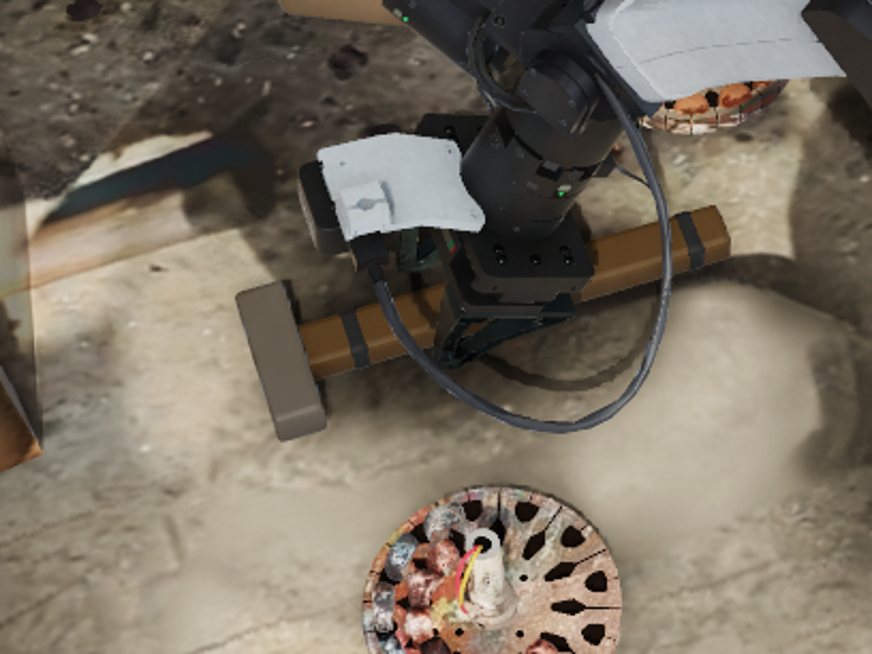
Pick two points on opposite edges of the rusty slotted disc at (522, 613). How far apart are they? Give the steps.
Real size ≈ 12.7 cm
Edge pixels: (361, 613), (621, 613)
Apparent size = 621 - 361 = 260 px
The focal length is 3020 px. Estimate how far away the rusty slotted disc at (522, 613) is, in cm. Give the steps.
Depth = focal length * real size / apparent size = 3020 * 12.7 / 260 = 147.5 cm
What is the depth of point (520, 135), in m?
1.426
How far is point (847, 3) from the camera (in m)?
1.149
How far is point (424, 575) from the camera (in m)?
1.479
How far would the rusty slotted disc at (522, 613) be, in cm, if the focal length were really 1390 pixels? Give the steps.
Depth = focal length * real size / apparent size = 1390 * 12.7 / 260 = 67.9 cm
